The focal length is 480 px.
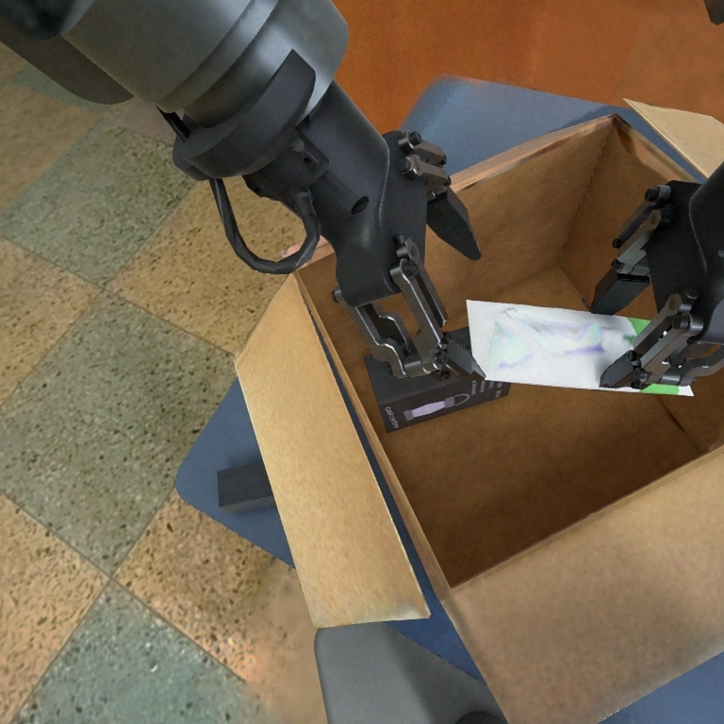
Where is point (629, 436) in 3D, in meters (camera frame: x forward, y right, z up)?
(0.629, 0.351, -0.098)

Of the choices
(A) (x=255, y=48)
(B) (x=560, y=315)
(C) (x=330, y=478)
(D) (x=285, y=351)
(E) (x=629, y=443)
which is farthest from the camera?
(E) (x=629, y=443)

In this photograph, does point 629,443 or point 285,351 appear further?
point 629,443

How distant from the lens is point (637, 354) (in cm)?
26.3

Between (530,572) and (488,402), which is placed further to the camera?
(488,402)

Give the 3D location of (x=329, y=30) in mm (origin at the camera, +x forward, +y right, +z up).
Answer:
(153, -10, 106)

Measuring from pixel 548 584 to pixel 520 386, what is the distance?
37.9 centimetres

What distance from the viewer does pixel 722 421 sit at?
0.554 metres

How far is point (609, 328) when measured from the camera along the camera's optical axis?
1.043 feet

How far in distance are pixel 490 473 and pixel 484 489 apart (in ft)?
0.076

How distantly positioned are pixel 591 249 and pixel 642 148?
0.171 metres

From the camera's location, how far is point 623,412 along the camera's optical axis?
2.113 feet

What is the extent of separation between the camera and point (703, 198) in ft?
0.669

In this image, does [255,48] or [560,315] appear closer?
[255,48]

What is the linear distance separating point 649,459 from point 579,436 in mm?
87

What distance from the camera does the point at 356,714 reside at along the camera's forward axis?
3.158ft

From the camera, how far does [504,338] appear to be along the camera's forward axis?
317 millimetres

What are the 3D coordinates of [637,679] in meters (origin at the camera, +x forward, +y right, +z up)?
(0.322, 0.185, -0.213)

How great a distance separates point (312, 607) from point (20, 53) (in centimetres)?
43.9

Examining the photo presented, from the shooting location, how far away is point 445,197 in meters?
0.278

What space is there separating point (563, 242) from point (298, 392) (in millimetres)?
478

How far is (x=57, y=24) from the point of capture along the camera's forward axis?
0.152 m

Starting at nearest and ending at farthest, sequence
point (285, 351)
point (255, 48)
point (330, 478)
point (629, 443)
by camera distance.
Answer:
1. point (255, 48)
2. point (330, 478)
3. point (285, 351)
4. point (629, 443)
